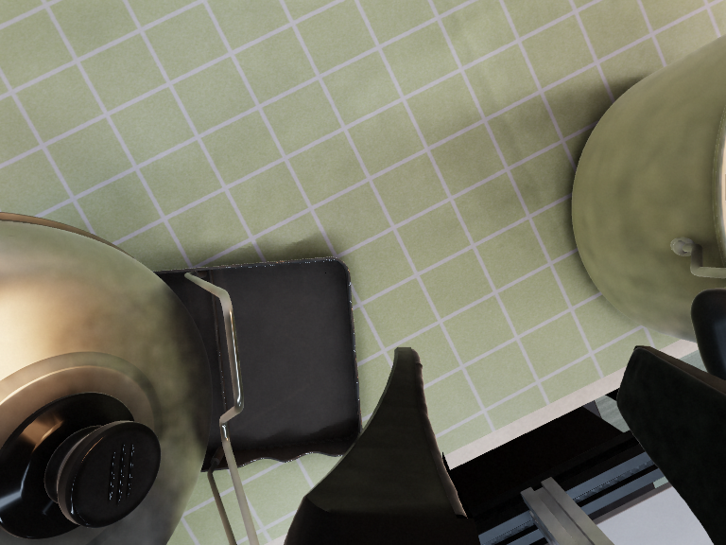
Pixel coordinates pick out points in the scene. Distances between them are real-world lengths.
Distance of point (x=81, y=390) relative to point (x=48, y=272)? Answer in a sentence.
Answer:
The vector from point (x=48, y=272) to point (x=81, y=390) has a length of 5.2 cm.
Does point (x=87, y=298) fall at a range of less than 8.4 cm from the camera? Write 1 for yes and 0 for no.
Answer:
0
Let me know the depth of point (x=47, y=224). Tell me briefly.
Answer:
The camera sees point (x=47, y=224) at a depth of 19.4 cm.
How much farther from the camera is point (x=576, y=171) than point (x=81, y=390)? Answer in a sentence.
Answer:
Point (x=576, y=171) is more remote from the camera than point (x=81, y=390) by 11.6 cm.
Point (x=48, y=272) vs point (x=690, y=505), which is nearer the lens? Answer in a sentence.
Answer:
When point (x=48, y=272) and point (x=690, y=505) are compared by distance to the camera, the closer is point (x=690, y=505).
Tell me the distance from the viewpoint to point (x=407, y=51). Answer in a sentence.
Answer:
In this image, the depth of point (x=407, y=51) is roughly 27.4 cm.
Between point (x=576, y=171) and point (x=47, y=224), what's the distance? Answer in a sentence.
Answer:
The segment joining point (x=576, y=171) and point (x=47, y=224) has a length of 32.9 cm.
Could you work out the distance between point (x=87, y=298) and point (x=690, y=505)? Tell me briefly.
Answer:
Straight-line distance, point (x=87, y=298) to point (x=690, y=505): 22.4 cm.
